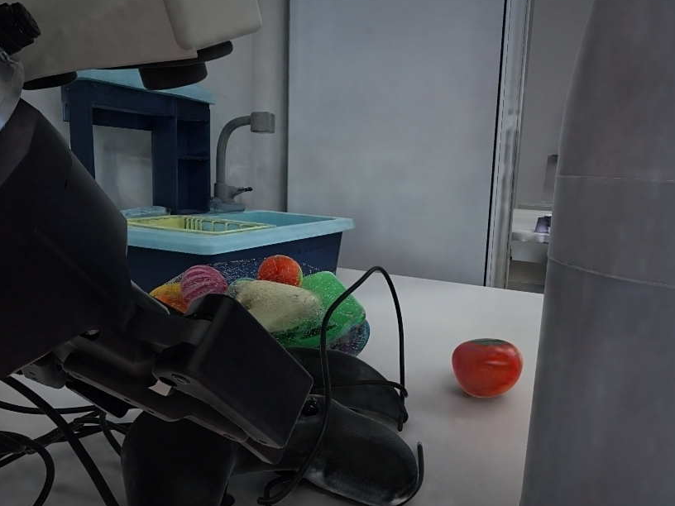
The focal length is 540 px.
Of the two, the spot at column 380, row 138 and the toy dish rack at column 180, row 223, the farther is the spot at column 380, row 138.
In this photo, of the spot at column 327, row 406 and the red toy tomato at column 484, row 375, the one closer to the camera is the spot at column 327, row 406.
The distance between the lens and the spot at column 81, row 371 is eighteen centimetres.
